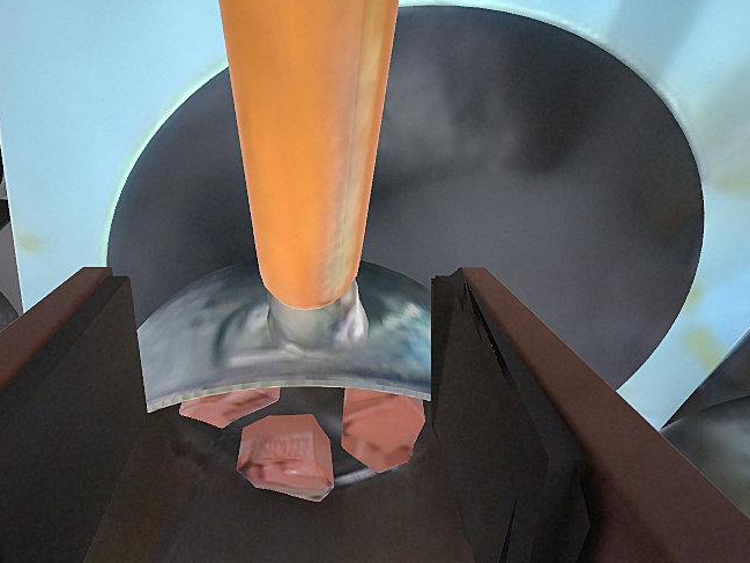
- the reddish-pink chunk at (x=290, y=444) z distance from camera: 24 cm
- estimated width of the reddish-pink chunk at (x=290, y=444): 5 cm
